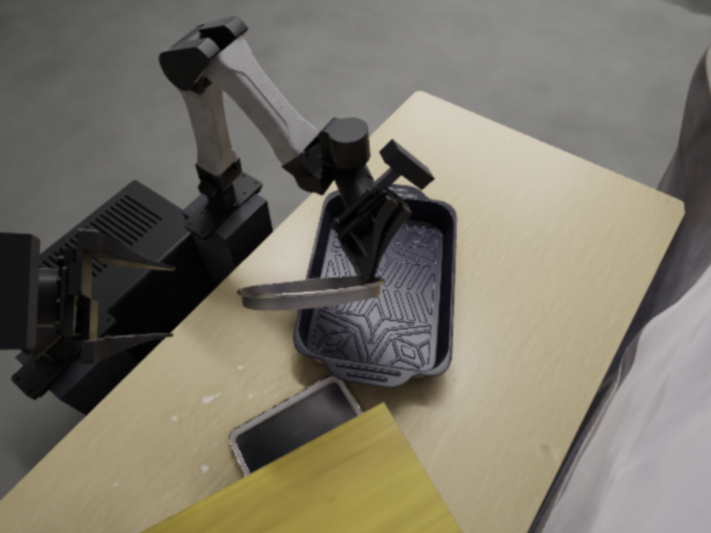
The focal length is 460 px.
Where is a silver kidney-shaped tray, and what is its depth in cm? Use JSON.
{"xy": [342, 291], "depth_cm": 53.5}
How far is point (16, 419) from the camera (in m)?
1.569
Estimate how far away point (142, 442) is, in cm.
78.8
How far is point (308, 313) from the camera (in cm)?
88.2
